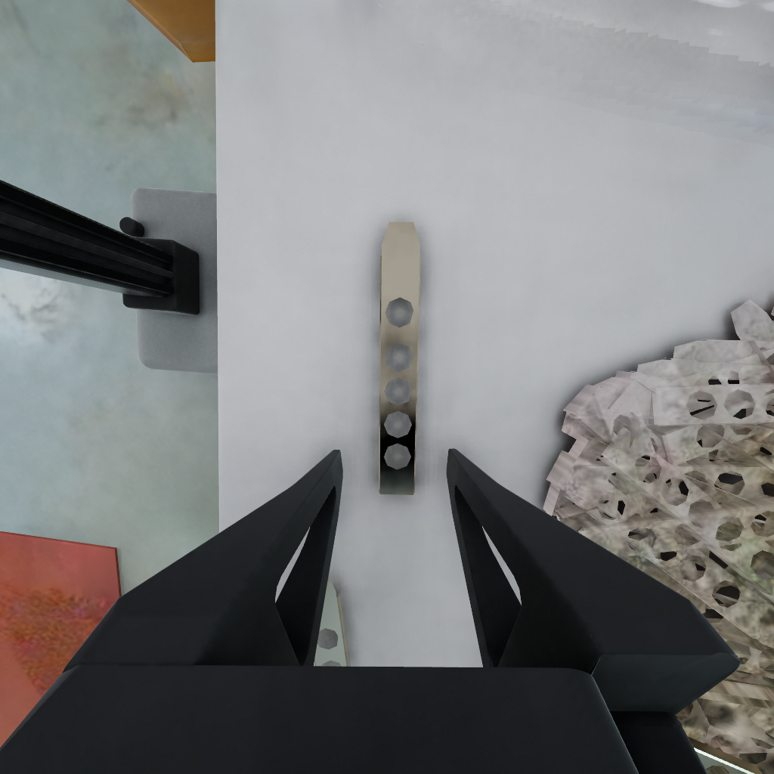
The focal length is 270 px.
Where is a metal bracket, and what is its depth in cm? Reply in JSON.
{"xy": [404, 278], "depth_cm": 11.3}
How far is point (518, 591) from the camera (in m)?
0.141
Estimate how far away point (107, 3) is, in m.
0.785
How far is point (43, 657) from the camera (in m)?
1.086
